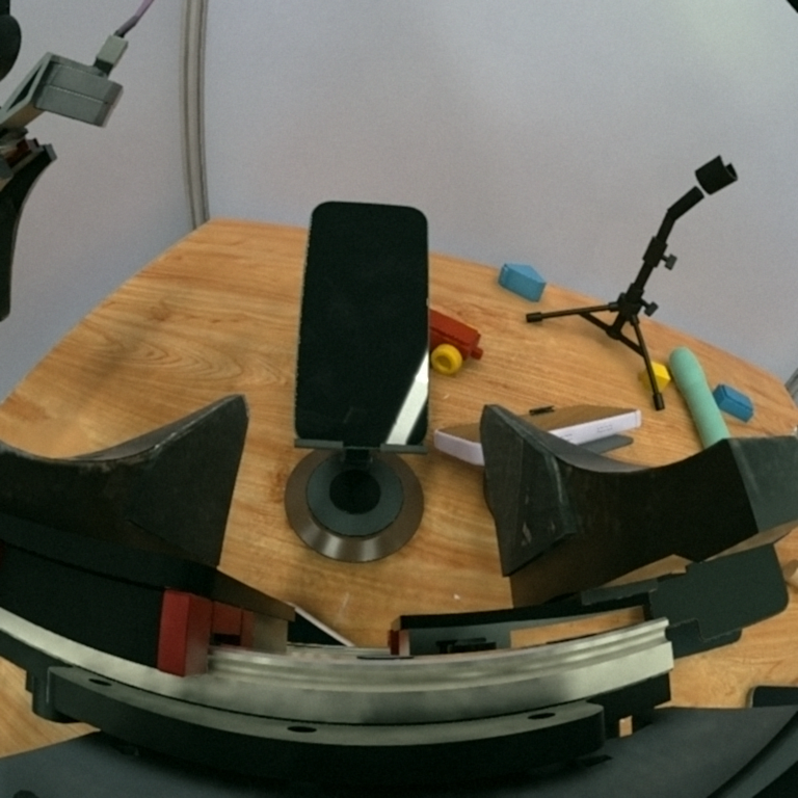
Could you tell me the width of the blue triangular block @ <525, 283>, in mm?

63 millimeters.

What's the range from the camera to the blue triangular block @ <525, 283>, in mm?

481 millimeters.

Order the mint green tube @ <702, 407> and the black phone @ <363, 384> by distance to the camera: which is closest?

The black phone.

